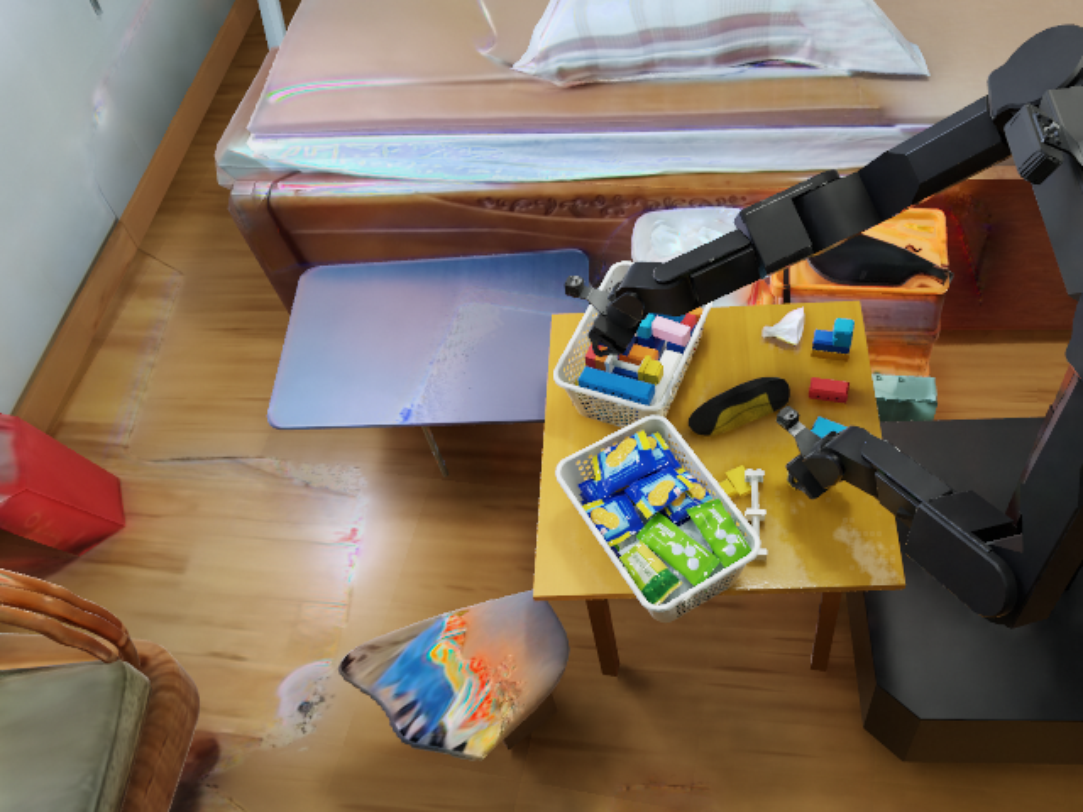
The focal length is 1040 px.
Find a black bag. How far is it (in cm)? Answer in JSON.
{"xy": [845, 259], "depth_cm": 198.7}
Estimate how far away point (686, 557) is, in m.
1.55
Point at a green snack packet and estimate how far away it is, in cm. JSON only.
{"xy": [657, 535], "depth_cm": 157.2}
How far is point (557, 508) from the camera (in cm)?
174.8
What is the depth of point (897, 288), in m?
1.96
